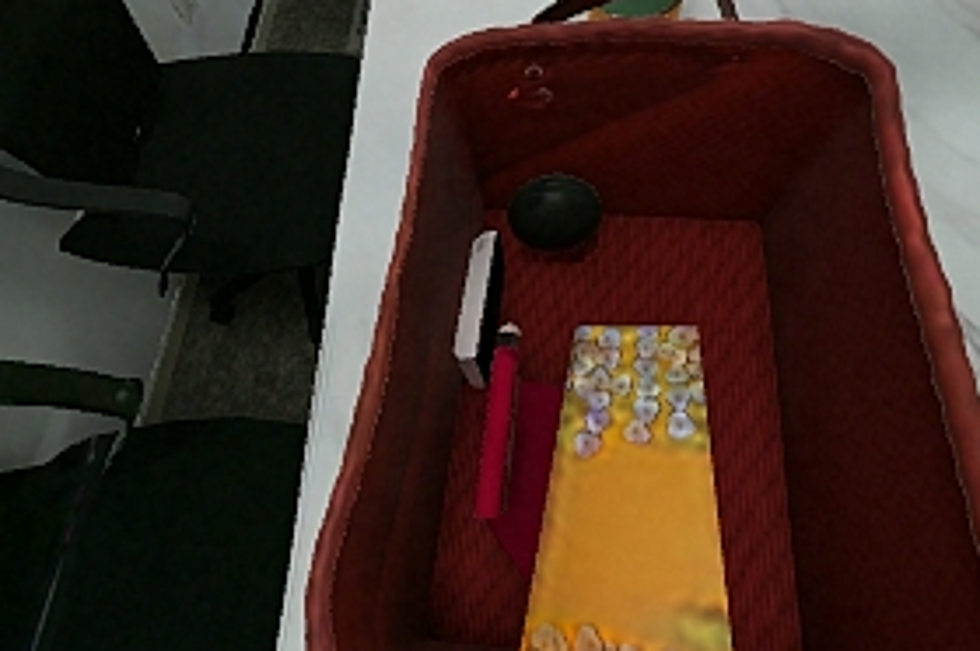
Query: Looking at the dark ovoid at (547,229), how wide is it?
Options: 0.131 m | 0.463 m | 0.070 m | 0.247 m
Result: 0.070 m
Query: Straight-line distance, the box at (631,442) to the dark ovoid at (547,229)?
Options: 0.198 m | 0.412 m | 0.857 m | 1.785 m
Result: 0.198 m
